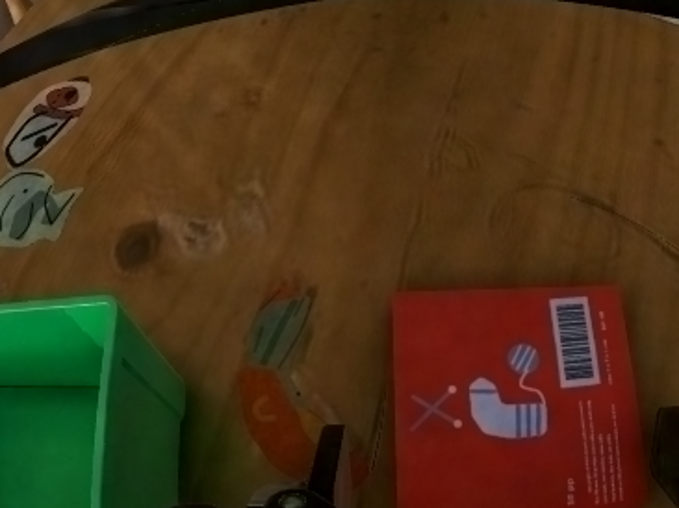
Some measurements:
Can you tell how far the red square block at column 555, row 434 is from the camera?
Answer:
about 14.3 centimetres
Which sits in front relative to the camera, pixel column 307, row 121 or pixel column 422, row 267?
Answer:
pixel column 422, row 267
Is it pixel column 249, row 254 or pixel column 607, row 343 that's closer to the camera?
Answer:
pixel column 607, row 343
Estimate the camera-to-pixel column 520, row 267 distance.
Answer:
about 19.1 centimetres
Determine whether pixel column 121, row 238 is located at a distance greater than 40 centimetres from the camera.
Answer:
no
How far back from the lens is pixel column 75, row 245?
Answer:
about 21.8 centimetres
